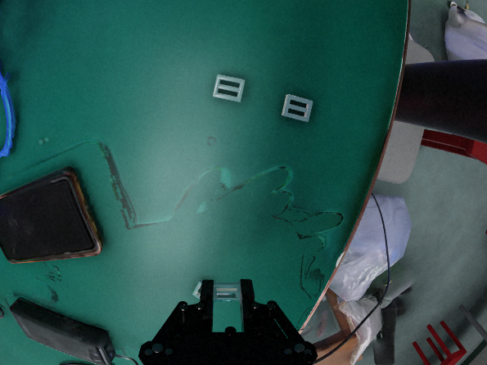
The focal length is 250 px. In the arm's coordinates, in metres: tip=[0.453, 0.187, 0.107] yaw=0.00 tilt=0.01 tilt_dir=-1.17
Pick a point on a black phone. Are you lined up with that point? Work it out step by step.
Black phone: pixel (15, 214)
Where the gripper would land: (226, 253)
Error right in the picture ~ -0.213 m
Error up in the picture ~ 0.031 m
Picture right, in the arm's axes = (cos(yaw), sin(yaw)) = (cos(0.00), sin(0.00)) = (1.000, 0.000)
Picture up, in the arm's axes = (-sin(yaw), cos(yaw)) = (0.000, 1.000)
Move = error right * picture right + error up * picture up = -0.213 * (1.000, 0.000) + 0.031 * (0.000, 1.000) = (-0.213, 0.031) m
Goal = tip + move = (0.453, 0.187) + (-0.213, 0.031) = (0.240, 0.218) m
Distance to move = sqrt((-0.213)**2 + 0.031**2) = 0.215 m
Lined up (within 0.02 m)? 0.215 >= 0.02, so no
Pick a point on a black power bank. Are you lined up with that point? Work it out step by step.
Black power bank: pixel (102, 348)
Where the gripper would land: (226, 253)
Error right in the picture ~ -0.154 m
Error up in the picture ~ -0.152 m
Picture right, in the arm's axes = (cos(yaw), sin(yaw)) = (cos(0.00), sin(0.00)) = (1.000, 0.000)
Picture up, in the arm's axes = (-sin(yaw), cos(yaw)) = (0.000, 1.000)
Move = error right * picture right + error up * picture up = -0.154 * (1.000, 0.000) + (-0.152) * (0.000, 1.000) = (-0.154, -0.152) m
Goal = tip + move = (0.453, 0.187) + (-0.154, -0.152) = (0.299, 0.035) m
Distance to move = sqrt((-0.154)**2 + (-0.152)**2) = 0.216 m
Lined up (within 0.02 m)? 0.216 >= 0.02, so no
